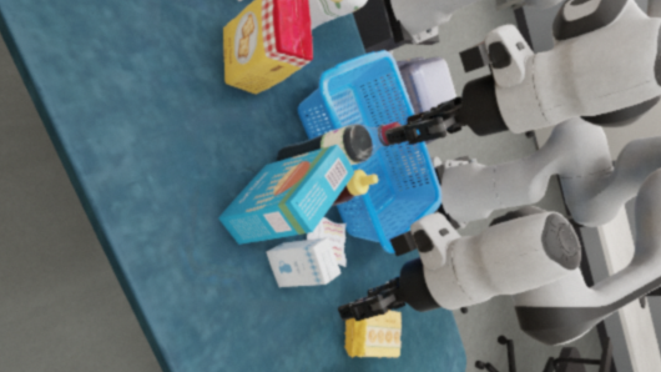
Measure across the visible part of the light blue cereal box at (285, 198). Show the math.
True size ~ 20.2 cm
Edges: (219, 218), (349, 180)
Size in the image = sqrt((349 - 219)**2 + (218 - 180)**2) = 135 px
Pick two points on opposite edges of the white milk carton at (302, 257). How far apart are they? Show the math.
True size ~ 7.1 cm
Edges: (300, 241), (306, 285)
Size in the image = sqrt((306 - 300)**2 + (285 - 241)**2) = 44 px
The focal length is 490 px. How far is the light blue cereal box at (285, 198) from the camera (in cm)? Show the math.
Distance from the camera = focal length * true size / size in the image = 490 * 20.2 / 135 = 73.3 cm
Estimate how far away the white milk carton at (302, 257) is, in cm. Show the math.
Distance from the camera = focal length * true size / size in the image = 490 * 7.1 / 44 = 79.1 cm
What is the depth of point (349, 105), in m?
1.041
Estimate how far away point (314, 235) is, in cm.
87.1
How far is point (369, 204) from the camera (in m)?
0.870
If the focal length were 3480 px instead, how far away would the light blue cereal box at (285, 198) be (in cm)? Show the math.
Distance from the camera = focal length * true size / size in the image = 3480 * 20.2 / 135 = 520.7 cm
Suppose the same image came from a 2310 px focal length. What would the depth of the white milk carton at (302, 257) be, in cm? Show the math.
Distance from the camera = focal length * true size / size in the image = 2310 * 7.1 / 44 = 372.8 cm
